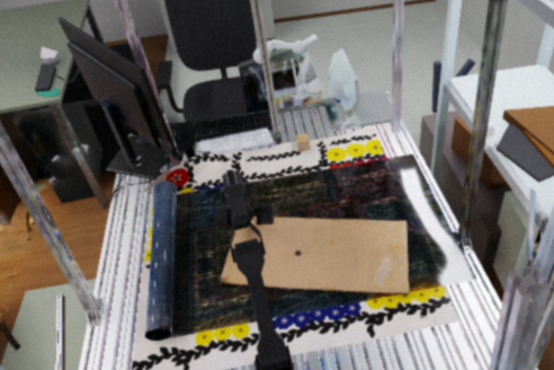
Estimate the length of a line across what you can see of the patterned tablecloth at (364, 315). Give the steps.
True size ≈ 11.9 cm
Opposite edges: (362, 301), (370, 340)
Apparent size = √((370 − 362)² + (340 − 301)²) = 40 px
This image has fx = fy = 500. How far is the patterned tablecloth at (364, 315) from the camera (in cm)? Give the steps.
Depth = focal length × true size ÷ apparent size = 500 × 11.9 ÷ 40 = 148.8 cm
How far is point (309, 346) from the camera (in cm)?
136.2
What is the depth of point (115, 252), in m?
1.670
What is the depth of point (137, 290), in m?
1.556
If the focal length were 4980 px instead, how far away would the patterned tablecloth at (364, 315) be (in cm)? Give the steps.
Depth = focal length × true size ÷ apparent size = 4980 × 11.9 ÷ 40 = 1481.5 cm
